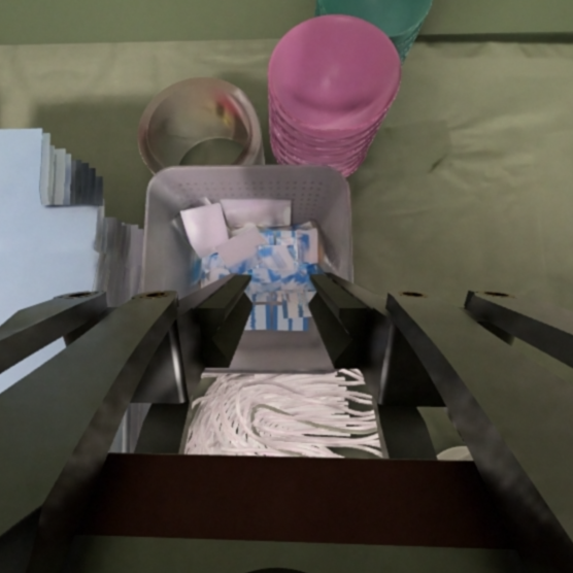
1. If the end effector should aim straight at the pink bowl @ column 323, row 62, what in-plane move is needed? Measure in centimeters.
2.9 to the right and 15.0 up
2. Left or right of the gripper: the small white card @ column 196, row 224?
left
3. Euclidean distance, fingertips → pixel column 3, row 149? Measure in centimeters. Just the number.
17.9
4. Which way and how far, horizontally and vertically, to line the fingers up with pixel column 228, row 181? Measure in centimeters.
3.7 to the left and 6.7 up
5. Where does pixel column 294, row 178 sit laterally compared with the fingertips? Measure in centimeters.
0.9 to the right
